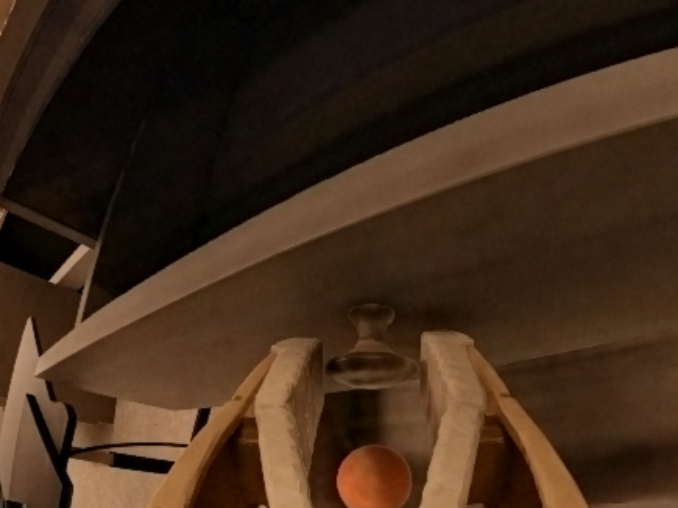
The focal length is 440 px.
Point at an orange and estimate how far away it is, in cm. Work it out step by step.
Pixel: (362, 471)
Endpoints: (336, 480), (411, 480)
Apparent size = 411 - 336 = 75 px
Actual size ≈ 7.5 cm
Distance from the camera = focal length · actual size / apparent size = 440 · 7.5 / 75 = 44.0 cm
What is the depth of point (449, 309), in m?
0.151
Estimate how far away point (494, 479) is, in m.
0.103
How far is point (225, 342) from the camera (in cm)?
18.4
